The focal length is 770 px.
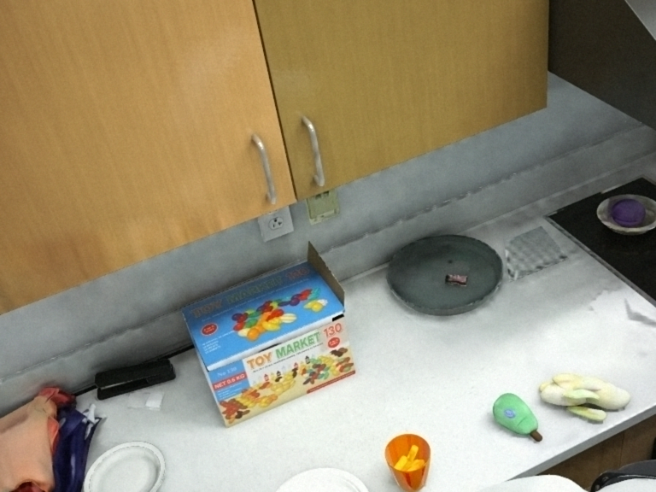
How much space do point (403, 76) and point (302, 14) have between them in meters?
0.20

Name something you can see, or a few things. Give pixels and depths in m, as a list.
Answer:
- orange cup (392, 454): 1.332 m
- black stapler (135, 374): 1.599 m
- colourful play food set box (267, 326): 1.447 m
- dark grey round plate (408, 272): 1.778 m

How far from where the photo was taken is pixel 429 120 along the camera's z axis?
121.0cm

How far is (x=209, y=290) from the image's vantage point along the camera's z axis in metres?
1.66

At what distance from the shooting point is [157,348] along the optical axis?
1.67 m

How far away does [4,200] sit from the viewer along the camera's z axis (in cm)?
99.6

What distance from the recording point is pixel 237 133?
108.5 centimetres

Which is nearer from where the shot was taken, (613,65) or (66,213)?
(66,213)

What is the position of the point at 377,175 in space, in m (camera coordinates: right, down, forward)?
(0.110, -0.155, 1.689)

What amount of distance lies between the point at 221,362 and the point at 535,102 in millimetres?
715

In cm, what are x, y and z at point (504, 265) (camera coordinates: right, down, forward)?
(40.2, 4.4, 175.4)

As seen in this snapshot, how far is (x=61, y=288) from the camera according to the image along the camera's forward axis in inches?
43.19

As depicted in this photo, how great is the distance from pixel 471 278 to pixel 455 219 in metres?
0.18

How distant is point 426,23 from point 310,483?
80.4 centimetres

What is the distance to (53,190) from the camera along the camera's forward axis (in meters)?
1.02

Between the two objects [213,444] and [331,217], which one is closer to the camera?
[213,444]

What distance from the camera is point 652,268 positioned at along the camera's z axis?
5.456ft

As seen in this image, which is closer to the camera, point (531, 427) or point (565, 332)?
point (531, 427)
